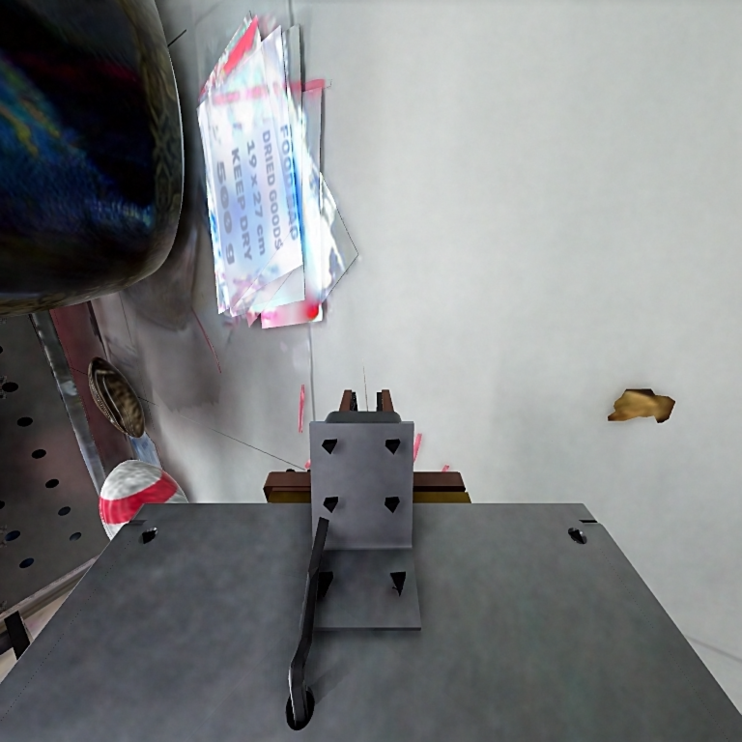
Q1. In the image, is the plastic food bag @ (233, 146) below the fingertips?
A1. no

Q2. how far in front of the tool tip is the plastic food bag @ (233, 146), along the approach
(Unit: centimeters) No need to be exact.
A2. 30

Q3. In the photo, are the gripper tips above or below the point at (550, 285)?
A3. below

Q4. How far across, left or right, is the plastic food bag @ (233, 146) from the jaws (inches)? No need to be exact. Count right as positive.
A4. -7

